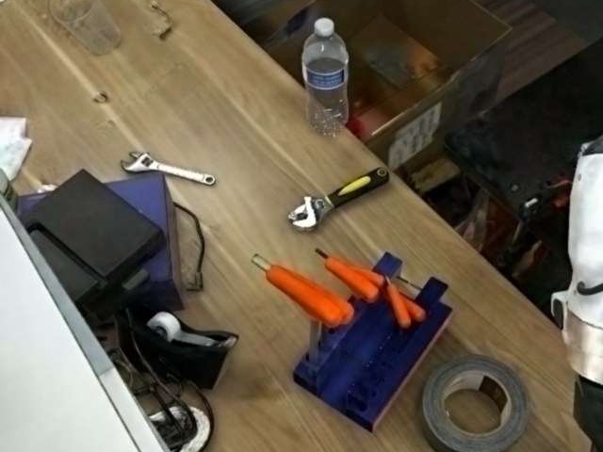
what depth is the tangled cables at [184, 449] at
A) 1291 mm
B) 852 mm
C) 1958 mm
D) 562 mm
B)
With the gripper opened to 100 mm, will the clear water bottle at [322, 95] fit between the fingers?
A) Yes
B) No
A)
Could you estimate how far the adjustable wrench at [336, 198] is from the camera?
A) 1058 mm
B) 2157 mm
A)
